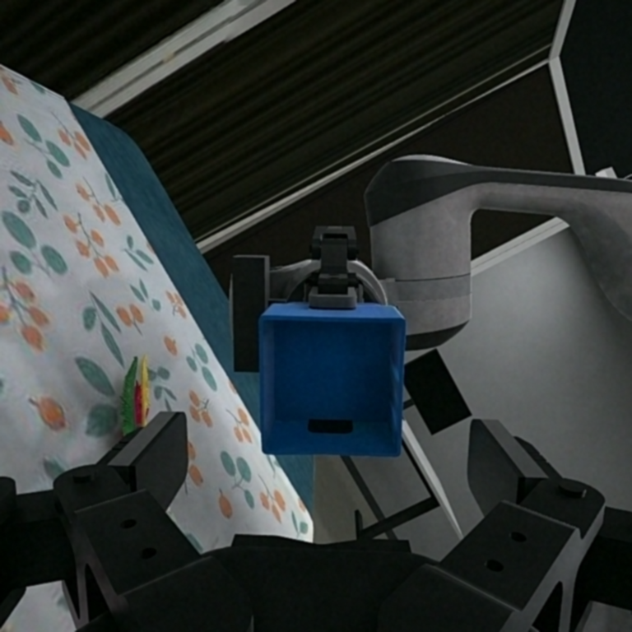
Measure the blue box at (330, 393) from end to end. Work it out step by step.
Real size ≈ 6.3 cm
Endpoints: (329, 455), (332, 310)
Size in pixels = √((332 − 329)² + (455 − 310)²) = 145 px
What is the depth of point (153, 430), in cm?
12.7
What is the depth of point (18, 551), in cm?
9.4
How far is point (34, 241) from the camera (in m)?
0.42
